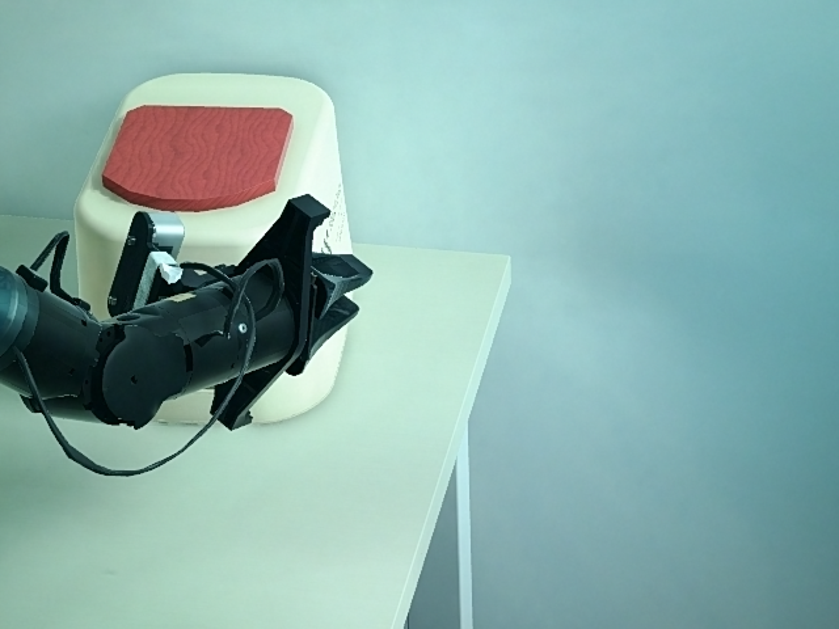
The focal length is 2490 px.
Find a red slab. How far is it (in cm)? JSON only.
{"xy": [205, 168], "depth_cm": 168.1}
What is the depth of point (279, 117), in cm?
173.7
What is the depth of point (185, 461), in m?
1.665
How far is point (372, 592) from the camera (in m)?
1.545
